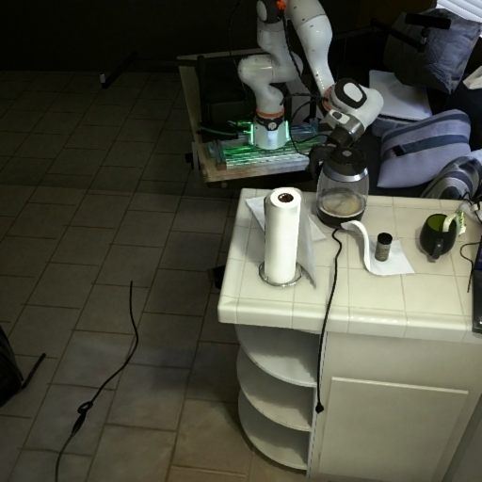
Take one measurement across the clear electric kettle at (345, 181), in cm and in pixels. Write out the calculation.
Physical size: about 15.8 cm
Edges: (317, 187), (368, 178)
Size in the image = sqrt((368 - 317)^2 + (187 - 178)^2) = 52 px
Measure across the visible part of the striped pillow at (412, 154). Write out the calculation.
Physical size: about 42.9 cm
Edges: (380, 165), (469, 135)
Size in the image = sqrt((469 - 380)^2 + (165 - 135)^2) = 94 px
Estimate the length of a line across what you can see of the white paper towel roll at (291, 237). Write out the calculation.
Physical size: about 13.0 cm
Edges: (265, 237), (311, 237)
Size in the image = 311 - 265 = 46 px
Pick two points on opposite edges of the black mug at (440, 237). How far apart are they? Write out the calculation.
Physical size: about 10.5 cm
Edges: (422, 226), (453, 245)
Size in the image = sqrt((453 - 422)^2 + (245 - 226)^2) = 36 px
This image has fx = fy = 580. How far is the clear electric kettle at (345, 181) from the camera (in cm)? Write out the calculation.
Depth = focal length * physical size / size in the image = 580 * 15.8 / 52 = 176.2 cm
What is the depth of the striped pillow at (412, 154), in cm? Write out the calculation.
Depth = focal length * physical size / size in the image = 580 * 42.9 / 94 = 264.7 cm
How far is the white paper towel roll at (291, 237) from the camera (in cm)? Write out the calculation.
Depth = focal length * physical size / size in the image = 580 * 13.0 / 46 = 163.9 cm
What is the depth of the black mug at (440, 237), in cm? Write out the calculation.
Depth = focal length * physical size / size in the image = 580 * 10.5 / 36 = 169.2 cm
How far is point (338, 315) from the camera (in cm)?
156.5
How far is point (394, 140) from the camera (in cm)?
285.1
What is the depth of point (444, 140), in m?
2.696
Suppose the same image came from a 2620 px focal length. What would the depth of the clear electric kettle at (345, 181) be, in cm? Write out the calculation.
Depth = focal length * physical size / size in the image = 2620 * 15.8 / 52 = 796.1 cm
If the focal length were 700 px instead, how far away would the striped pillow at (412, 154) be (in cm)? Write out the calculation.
Depth = focal length * physical size / size in the image = 700 * 42.9 / 94 = 319.5 cm
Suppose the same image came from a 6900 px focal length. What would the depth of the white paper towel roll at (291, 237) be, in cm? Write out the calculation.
Depth = focal length * physical size / size in the image = 6900 * 13.0 / 46 = 1950.0 cm
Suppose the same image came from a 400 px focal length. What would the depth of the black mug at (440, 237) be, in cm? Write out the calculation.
Depth = focal length * physical size / size in the image = 400 * 10.5 / 36 = 116.7 cm
